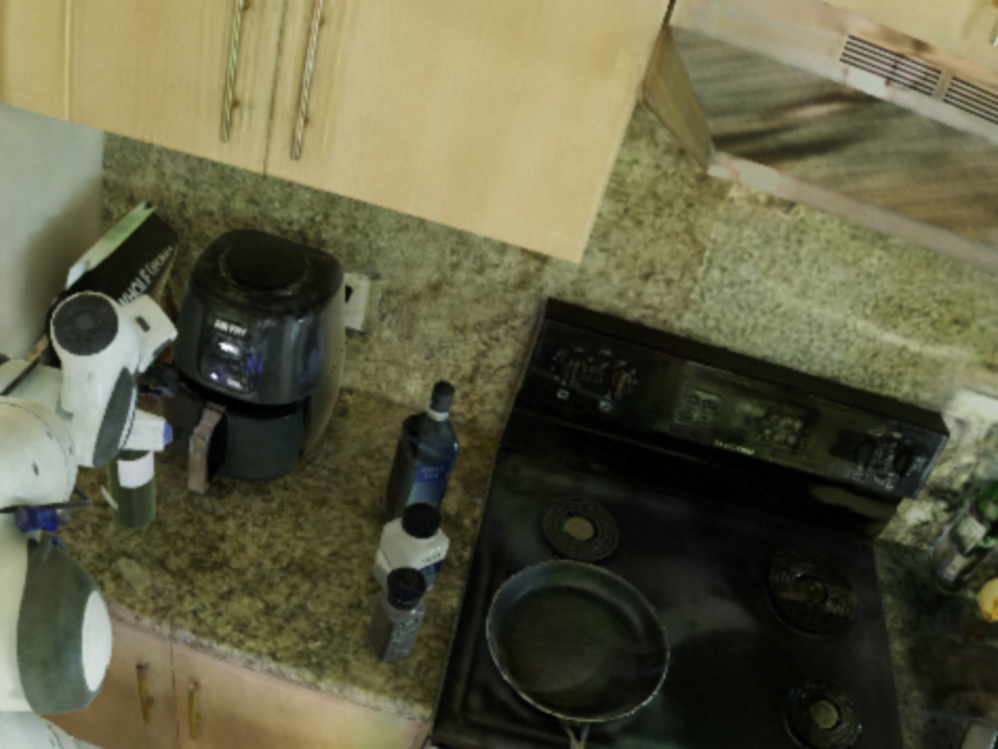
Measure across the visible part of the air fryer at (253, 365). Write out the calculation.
Physical size ≈ 40.1 cm
Edge pixels: (220, 475), (291, 239)
Size in pixels = √((291 − 220)² + (475 − 239)²) = 246 px
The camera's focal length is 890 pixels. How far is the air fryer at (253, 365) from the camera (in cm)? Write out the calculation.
Depth = focal length × physical size / size in pixels = 890 × 40.1 / 246 = 145.1 cm
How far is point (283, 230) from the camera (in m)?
1.492
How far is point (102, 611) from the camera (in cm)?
51.9
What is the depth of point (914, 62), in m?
0.850
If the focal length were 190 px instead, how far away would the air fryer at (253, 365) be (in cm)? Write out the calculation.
Depth = focal length × physical size / size in pixels = 190 × 40.1 / 246 = 31.0 cm
